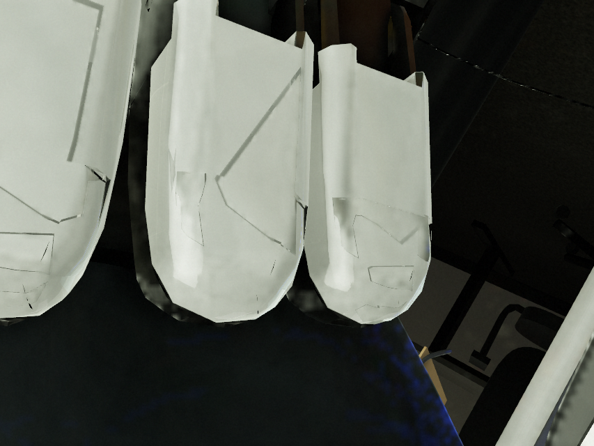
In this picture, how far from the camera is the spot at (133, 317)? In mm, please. 93 mm
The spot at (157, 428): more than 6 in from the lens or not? no
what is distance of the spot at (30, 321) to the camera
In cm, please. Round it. 8 cm
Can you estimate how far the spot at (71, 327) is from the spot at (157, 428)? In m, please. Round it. 0.02 m
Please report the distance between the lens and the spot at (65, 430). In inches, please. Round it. 3 in
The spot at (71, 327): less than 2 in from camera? no
